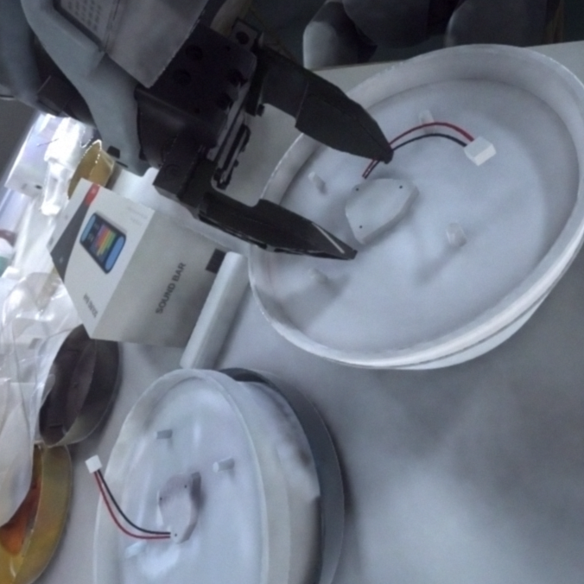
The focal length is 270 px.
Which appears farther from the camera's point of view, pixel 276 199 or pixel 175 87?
pixel 276 199

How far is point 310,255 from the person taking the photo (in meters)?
0.137

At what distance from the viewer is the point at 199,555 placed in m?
0.171

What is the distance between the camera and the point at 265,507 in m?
0.135

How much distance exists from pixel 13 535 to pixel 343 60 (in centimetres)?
88.4

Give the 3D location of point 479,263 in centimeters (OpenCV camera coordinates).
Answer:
(7.6, -1.2, 10.6)

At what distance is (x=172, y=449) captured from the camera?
0.690 ft

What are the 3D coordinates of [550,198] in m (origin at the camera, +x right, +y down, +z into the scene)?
(0.098, -0.036, 0.097)

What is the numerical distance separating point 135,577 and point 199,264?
10.01 inches

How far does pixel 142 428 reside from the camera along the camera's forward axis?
0.239m

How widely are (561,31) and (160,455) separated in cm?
141.9

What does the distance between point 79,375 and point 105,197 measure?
12.35 inches

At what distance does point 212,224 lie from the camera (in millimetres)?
127

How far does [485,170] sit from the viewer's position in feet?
0.377

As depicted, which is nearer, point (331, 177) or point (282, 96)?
point (282, 96)

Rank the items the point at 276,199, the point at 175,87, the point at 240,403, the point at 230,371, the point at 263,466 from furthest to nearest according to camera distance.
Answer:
the point at 230,371, the point at 276,199, the point at 240,403, the point at 263,466, the point at 175,87

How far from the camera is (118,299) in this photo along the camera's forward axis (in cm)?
27.6
